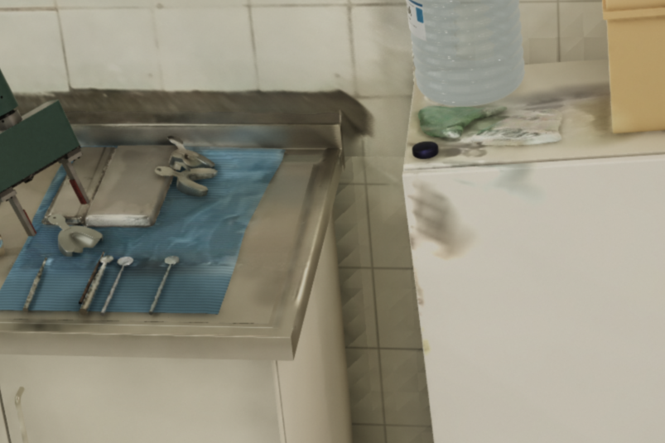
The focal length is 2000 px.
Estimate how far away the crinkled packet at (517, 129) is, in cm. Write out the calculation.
Real span ≈ 11.6 cm
Endpoints: (476, 133), (559, 125)
Apparent span = √((559 - 476)² + (133 - 125)²) = 83 px
Depth = focal length × real span / apparent span = 2000 × 11.6 / 83 = 279.5 cm
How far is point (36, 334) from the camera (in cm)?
274.8
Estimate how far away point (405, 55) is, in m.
3.016
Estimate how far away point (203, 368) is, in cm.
275.7
